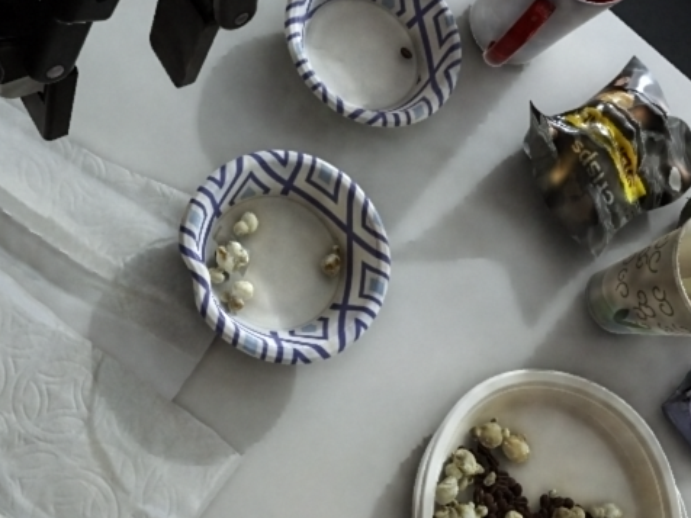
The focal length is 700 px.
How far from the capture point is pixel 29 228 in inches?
17.62

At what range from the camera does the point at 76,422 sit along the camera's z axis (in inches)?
17.30

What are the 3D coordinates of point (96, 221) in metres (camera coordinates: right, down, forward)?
(-0.173, -0.026, 0.471)

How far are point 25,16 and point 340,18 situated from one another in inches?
17.77

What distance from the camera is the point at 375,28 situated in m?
0.584

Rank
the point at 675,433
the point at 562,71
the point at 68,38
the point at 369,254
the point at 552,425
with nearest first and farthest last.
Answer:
1. the point at 68,38
2. the point at 369,254
3. the point at 552,425
4. the point at 675,433
5. the point at 562,71

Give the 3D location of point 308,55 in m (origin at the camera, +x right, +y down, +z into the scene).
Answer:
(-0.030, -0.165, 0.557)

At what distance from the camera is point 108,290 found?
0.461 metres

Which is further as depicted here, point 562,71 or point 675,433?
point 562,71

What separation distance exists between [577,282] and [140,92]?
1.260 ft

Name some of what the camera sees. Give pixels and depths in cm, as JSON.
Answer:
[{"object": "black snack bag", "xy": [595, 195], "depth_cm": 58.2}, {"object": "patterned bowl", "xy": [283, 261], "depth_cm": 51.1}, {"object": "white plate", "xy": [561, 414], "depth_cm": 56.1}, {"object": "paper cup", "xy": [624, 292], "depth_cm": 54.3}]

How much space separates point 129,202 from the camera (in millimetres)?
482

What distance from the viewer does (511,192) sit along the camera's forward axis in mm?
595

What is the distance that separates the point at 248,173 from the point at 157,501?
0.227 meters

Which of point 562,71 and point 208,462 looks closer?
point 208,462

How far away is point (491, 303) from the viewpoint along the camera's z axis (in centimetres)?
56.5

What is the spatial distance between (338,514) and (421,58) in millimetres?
367

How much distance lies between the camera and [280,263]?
510 mm
